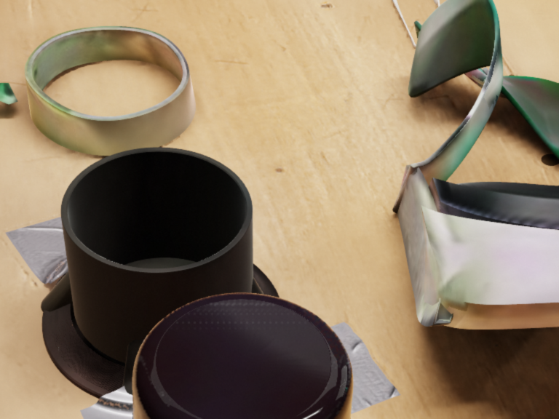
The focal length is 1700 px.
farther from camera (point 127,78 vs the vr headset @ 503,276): Point 127,78.
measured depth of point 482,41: 80.7 cm.
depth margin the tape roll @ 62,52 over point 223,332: 31.4 cm.
